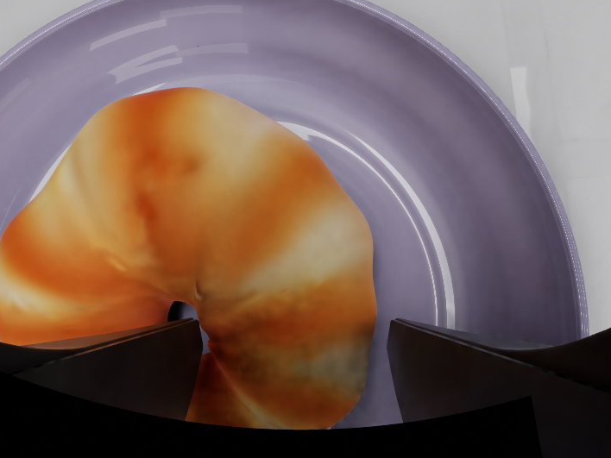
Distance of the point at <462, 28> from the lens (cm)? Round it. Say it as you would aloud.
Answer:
Sixteen centimetres
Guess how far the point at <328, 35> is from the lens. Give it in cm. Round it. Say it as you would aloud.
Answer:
Fourteen centimetres
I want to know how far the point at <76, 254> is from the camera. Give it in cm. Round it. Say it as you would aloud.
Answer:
Eleven centimetres
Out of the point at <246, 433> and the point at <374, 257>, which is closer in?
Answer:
The point at <246, 433>
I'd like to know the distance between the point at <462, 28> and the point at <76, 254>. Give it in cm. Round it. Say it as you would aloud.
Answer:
Fourteen centimetres
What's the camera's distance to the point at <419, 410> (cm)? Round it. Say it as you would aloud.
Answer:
Ten centimetres
